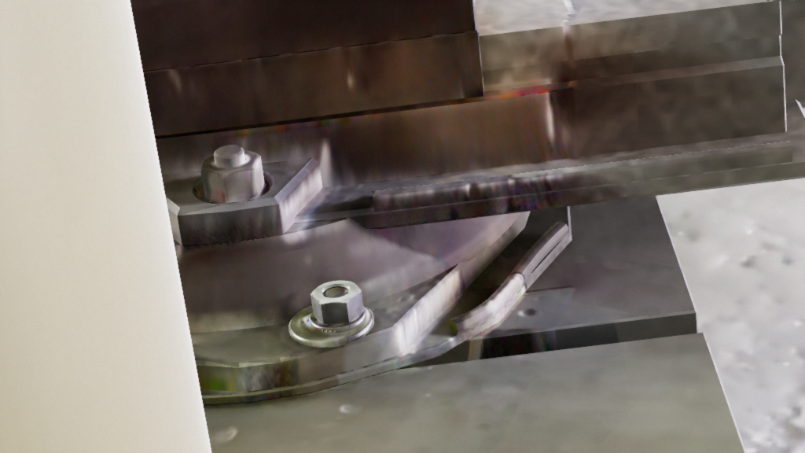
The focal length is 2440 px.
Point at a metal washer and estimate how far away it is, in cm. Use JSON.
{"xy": [301, 321], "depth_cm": 101.4}
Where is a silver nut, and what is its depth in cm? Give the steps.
Position in the image: (335, 306)
Edges: (312, 306), (362, 298)
Apparent size = sqrt((362 - 312)**2 + (306 - 298)**2) = 51 px
Actual size ~ 2.1 cm
Depth = focal length * actual size / apparent size = 2440 * 2.1 / 51 = 100.5 cm
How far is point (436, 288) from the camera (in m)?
1.038
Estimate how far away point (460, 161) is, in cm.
105.4
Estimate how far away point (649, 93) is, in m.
1.045
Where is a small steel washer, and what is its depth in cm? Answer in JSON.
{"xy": [321, 327], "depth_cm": 100.2}
